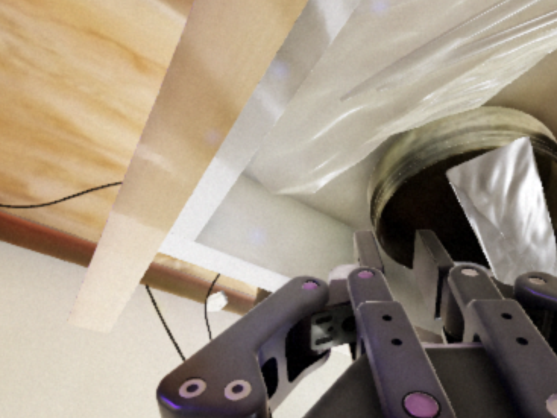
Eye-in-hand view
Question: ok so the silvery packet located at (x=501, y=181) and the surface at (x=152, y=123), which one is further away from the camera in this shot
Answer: the silvery packet located at (x=501, y=181)

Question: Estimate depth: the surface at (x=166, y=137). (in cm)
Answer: 9.8 cm

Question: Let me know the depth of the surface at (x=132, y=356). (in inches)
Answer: 51.7 in

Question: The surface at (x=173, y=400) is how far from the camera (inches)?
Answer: 3.1 in

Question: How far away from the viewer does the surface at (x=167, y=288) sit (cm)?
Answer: 151.9 cm

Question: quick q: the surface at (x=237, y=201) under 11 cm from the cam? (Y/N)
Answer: N

